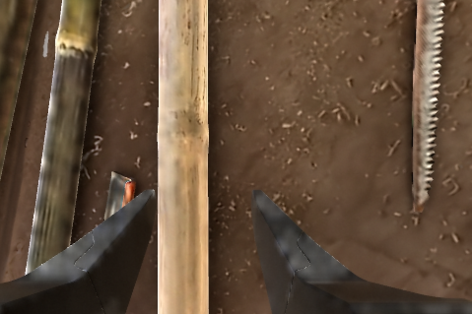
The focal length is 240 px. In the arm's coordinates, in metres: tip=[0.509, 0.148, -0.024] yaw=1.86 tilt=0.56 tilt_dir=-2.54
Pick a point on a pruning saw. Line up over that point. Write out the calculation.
Pruning saw: at (431, 4)
Where the gripper would land: (225, 186)
Gap right in the image: about 0.133 m
Gap up in the image: about 0.118 m
Image right, in the arm's axes = (cos(yaw), sin(yaw)) = (cos(1.86), sin(1.86)) = (-0.285, 0.958)
Image up, in the arm's axes = (-sin(yaw), cos(yaw)) = (-0.958, -0.285)
Move = gap right * image right + gap up * image up = 0.133 * (-0.285, 0.958) + 0.118 * (-0.958, -0.285) = (-0.151, 0.094) m
Target = tip + move = (0.509, 0.148) + (-0.151, 0.094) = (0.358, 0.242) m
Length of the move = sqrt((-0.151)^2 + 0.094^2) = 0.178 m
Lined up before the move (within 0.02 m)? 0.178 >= 0.02, so no
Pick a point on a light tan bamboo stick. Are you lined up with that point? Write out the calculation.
Light tan bamboo stick: at (190, 37)
Where the gripper would land: (225, 186)
Gap right in the image: about -0.017 m
Gap up in the image: about 0.097 m
Image right, in the arm's axes = (cos(yaw), sin(yaw)) = (cos(1.86), sin(1.86)) = (-0.285, 0.958)
Image up, in the arm's axes = (-sin(yaw), cos(yaw)) = (-0.958, -0.285)
Move = gap right * image right + gap up * image up = -0.017 * (-0.285, 0.958) + 0.097 * (-0.958, -0.285) = (-0.088, -0.044) m
Target = tip + move = (0.509, 0.148) + (-0.088, -0.044) = (0.421, 0.104) m
Length of the move = sqrt((-0.088)^2 + (-0.044)^2) = 0.098 m
Lined up (within 0.02 m)? 0.098 >= 0.02, so no
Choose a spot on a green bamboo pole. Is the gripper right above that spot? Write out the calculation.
Green bamboo pole: at (70, 136)
Where the gripper would land: (225, 186)
Gap right in the image: about -0.116 m
Gap up in the image: about 0.038 m
Image right, in the arm's axes = (cos(yaw), sin(yaw)) = (cos(1.86), sin(1.86)) = (-0.285, 0.958)
Image up, in the arm's axes = (-sin(yaw), cos(yaw)) = (-0.958, -0.285)
Move = gap right * image right + gap up * image up = -0.116 * (-0.285, 0.958) + 0.038 * (-0.958, -0.285) = (-0.003, -0.122) m
Target = tip + move = (0.509, 0.148) + (-0.003, -0.122) = (0.506, 0.026) m
Length of the move = sqrt((-0.003)^2 + (-0.122)^2) = 0.122 m
Lined up (within 0.02 m)? 0.122 >= 0.02, so no
